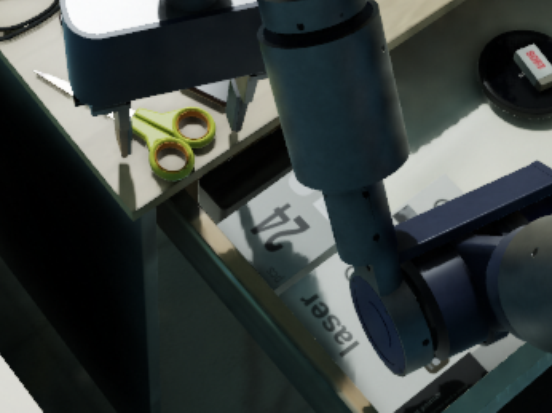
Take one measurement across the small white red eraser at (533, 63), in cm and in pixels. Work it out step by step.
True size ≈ 4.2 cm
Opposite edges: (521, 47), (550, 85)
Apparent size = √((550 - 521)² + (85 - 47)²) = 48 px
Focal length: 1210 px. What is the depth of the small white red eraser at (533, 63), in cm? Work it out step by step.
Depth = focal length × true size / apparent size = 1210 × 4.2 / 48 = 105.9 cm
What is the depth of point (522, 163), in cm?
102.3
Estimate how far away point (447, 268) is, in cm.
76.3
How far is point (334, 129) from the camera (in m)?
0.686
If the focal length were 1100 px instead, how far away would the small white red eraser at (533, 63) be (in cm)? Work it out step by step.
Depth = focal length × true size / apparent size = 1100 × 4.2 / 48 = 96.2 cm
